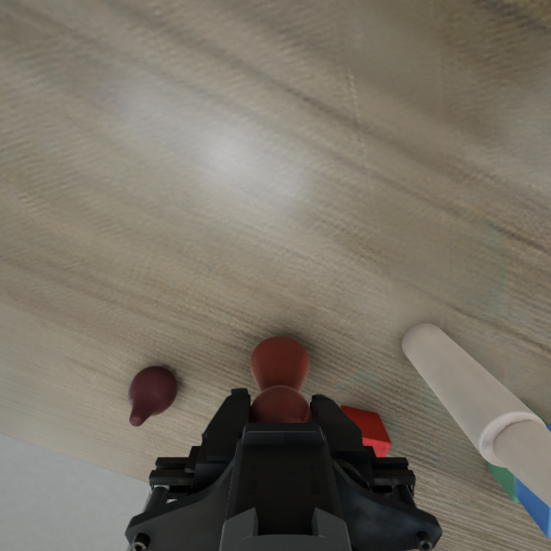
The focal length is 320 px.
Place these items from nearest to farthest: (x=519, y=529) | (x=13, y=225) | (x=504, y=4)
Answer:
(x=504, y=4)
(x=13, y=225)
(x=519, y=529)

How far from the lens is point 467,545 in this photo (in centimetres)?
28.2

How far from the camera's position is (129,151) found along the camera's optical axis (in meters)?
0.190

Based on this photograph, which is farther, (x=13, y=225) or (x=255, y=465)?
(x=13, y=225)

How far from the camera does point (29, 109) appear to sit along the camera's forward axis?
0.184 metres

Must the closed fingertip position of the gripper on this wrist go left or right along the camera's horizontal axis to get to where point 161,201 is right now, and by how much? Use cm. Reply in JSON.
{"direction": "left", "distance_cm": 7.3}

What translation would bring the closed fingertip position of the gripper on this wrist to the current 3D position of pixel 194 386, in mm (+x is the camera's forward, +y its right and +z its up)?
(68, -62, -11)

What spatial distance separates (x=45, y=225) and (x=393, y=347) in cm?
24.4

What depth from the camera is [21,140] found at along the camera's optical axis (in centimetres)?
18.8

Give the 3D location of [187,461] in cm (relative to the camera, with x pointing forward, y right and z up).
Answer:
(12.4, -3.4, -7.2)

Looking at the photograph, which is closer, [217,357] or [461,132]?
[461,132]

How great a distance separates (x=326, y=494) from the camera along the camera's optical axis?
3.12 inches

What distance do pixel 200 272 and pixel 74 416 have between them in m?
0.152

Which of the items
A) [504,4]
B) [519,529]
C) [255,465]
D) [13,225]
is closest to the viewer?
[255,465]

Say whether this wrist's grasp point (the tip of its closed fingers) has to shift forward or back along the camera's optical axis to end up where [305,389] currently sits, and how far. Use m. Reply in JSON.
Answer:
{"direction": "forward", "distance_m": 0.069}

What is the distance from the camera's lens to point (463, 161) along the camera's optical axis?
0.193m

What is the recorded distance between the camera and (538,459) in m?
0.122

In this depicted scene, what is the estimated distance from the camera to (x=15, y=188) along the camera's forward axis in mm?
196

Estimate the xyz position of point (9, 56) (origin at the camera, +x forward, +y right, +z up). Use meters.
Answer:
(0.176, -0.146, 0.120)

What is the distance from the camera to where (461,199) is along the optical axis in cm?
19.9

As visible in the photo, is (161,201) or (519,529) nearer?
(161,201)

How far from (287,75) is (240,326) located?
156 mm

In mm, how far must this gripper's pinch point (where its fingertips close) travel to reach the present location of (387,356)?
100

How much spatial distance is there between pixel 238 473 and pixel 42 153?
20.7 centimetres

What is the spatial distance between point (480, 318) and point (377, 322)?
2.80 inches

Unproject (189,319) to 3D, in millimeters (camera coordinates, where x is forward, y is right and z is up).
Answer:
(221, -59, -30)

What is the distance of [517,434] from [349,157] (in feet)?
0.519
